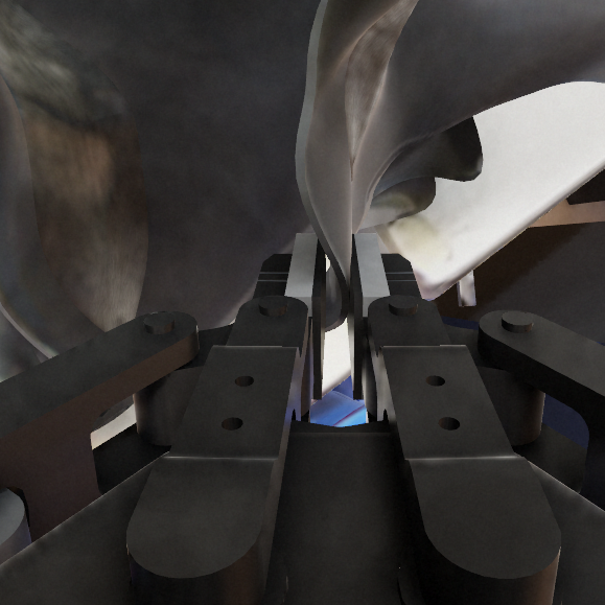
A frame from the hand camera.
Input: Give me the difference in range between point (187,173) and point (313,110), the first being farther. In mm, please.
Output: 117 millimetres behind.
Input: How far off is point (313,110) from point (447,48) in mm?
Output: Estimated: 92 millimetres.
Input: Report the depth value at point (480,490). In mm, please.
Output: Looks like 66 millimetres.
